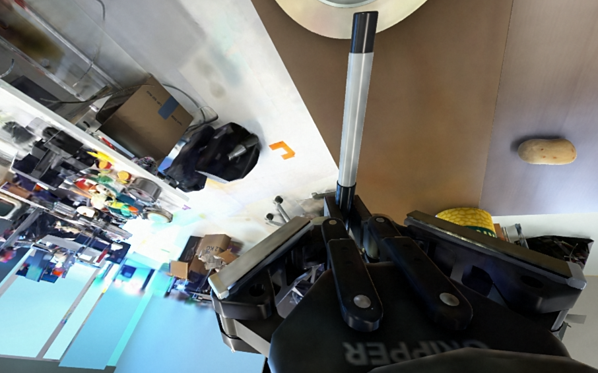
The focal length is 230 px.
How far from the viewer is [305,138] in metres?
1.390

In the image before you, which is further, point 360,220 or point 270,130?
point 270,130

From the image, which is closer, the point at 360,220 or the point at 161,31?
the point at 360,220

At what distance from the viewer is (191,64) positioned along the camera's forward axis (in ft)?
3.758

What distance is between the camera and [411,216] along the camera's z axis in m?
0.118

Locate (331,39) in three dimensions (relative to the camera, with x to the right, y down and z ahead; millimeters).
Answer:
(24, -110, 177)

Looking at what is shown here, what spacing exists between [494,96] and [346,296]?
0.208 m

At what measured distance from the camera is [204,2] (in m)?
0.922

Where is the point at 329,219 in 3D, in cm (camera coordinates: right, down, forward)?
(1.6, 1.9, 12.8)

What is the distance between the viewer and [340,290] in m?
0.074

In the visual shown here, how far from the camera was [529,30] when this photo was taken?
25.6cm

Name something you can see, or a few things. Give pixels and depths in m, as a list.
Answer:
- potato (531, 155): 0.343 m
- marker (348, 171): 0.134 m

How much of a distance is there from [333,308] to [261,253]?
3.5 centimetres

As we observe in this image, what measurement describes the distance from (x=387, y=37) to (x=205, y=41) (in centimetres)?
114.0

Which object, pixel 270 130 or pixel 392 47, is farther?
pixel 270 130

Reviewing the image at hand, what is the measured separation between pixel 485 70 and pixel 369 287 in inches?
7.48

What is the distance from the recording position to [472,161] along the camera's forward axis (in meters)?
0.244

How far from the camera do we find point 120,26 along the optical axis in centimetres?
105.8
